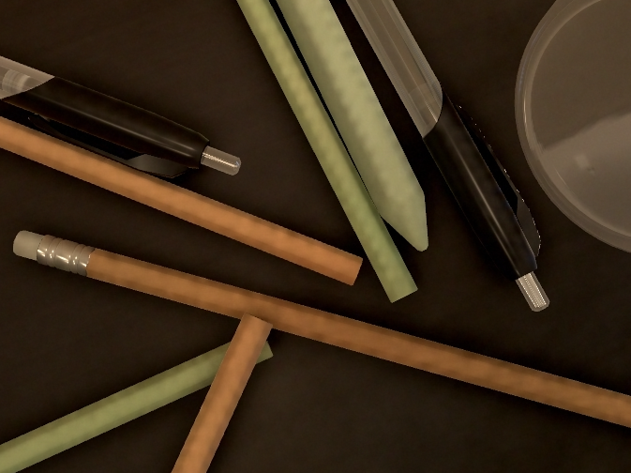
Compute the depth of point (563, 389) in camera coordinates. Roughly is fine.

Relative to the camera, point (563, 389) sits at a depth of 0.19 m.

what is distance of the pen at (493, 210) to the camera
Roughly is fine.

From where the picture was taken, the pen at (493, 210) is about 0.19 m away.

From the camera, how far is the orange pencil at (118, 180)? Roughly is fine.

The distance between the lens and the orange pencil at (118, 180) is 0.20 m.

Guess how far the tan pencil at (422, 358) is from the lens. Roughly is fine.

The tan pencil at (422, 358) lies at roughly 0.19 m from the camera.

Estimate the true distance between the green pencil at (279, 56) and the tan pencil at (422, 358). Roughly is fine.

The direct distance between the green pencil at (279, 56) and the tan pencil at (422, 358) works out to 0.08 m.

